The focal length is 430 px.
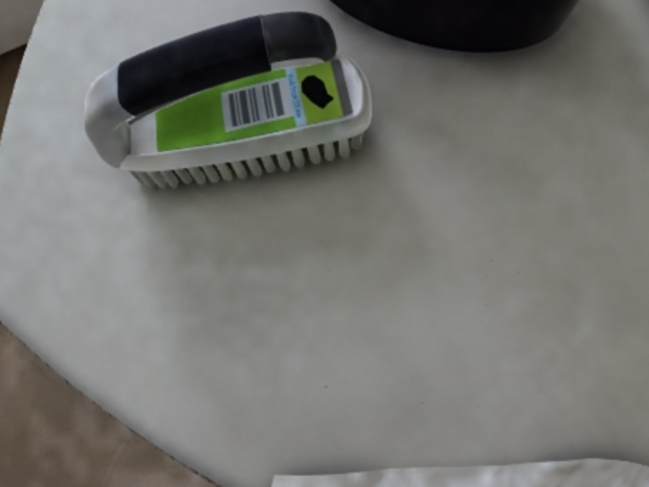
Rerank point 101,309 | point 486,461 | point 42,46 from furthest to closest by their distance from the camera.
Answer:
1. point 42,46
2. point 101,309
3. point 486,461

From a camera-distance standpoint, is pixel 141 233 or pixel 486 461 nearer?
pixel 486 461

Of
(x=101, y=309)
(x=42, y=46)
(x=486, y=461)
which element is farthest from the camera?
(x=42, y=46)

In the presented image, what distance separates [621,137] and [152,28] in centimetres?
24.6

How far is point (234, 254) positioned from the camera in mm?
167

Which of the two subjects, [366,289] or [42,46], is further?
[42,46]

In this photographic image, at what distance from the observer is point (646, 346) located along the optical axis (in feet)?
0.489

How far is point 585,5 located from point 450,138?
14.0cm

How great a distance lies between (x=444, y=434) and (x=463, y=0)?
0.570 ft

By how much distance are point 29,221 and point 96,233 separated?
0.148 feet

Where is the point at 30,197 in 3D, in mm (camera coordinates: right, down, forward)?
(-148, -27, 181)

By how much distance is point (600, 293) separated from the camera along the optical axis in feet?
0.512

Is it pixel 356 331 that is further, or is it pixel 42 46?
pixel 42 46

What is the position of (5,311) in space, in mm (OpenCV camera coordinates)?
(-158, 28, 168)

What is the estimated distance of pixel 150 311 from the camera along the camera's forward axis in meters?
0.164

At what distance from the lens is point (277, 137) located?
5.80 inches

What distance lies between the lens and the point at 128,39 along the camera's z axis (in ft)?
0.651

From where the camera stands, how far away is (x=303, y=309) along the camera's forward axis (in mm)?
161

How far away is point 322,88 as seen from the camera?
151 millimetres

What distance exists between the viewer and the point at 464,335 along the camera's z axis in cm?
15.6

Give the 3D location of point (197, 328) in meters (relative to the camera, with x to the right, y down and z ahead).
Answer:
(-0.051, 0.033, 0.162)

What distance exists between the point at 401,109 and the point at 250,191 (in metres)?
0.073

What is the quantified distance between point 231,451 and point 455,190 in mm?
138
